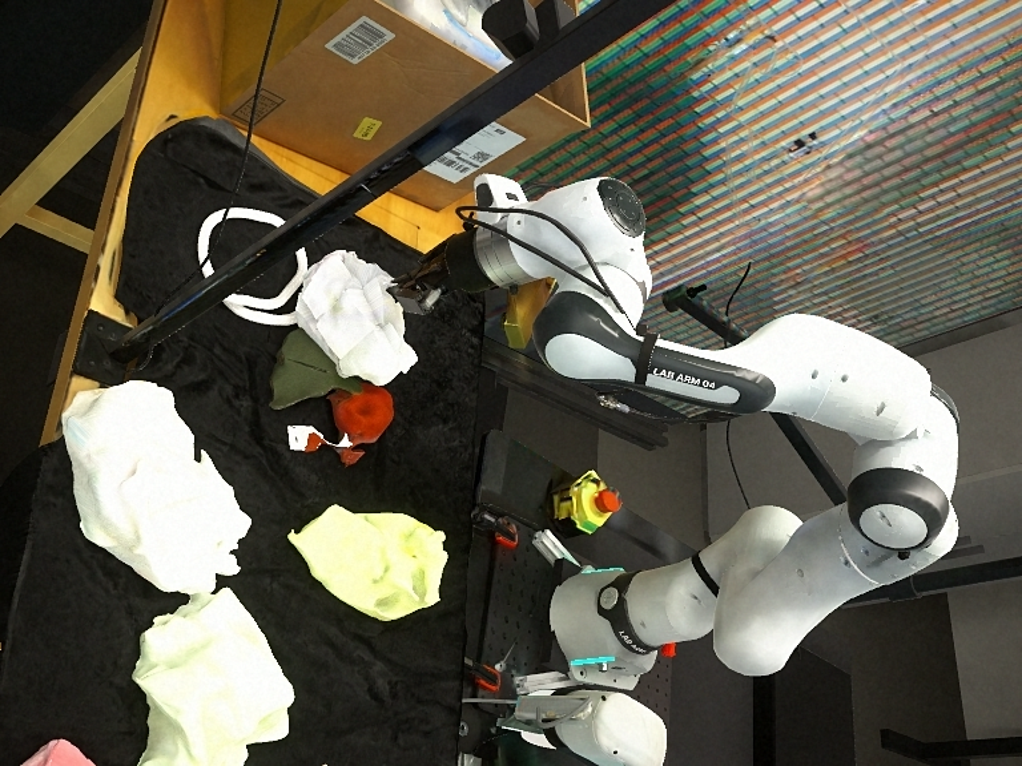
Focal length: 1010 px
| the yellow-green cloth at pixel (370, 565) width (real) | 0.12 meters |
| the yellow-green cloth at pixel (370, 565) actual length | 0.17 meters |
| 3D dist the white cloth at pixel (369, 325) to the white rope at pixel (234, 299) | 0.17 meters |
| line length the yellow-green cloth at pixel (370, 565) to the emergency stop button at pixel (582, 498) | 0.51 meters |
| nearer the camera, the white cloth at pixel (369, 325) or the emergency stop button at pixel (582, 498) | The white cloth |
| the white cloth at pixel (369, 325) maximum length | 0.19 meters |
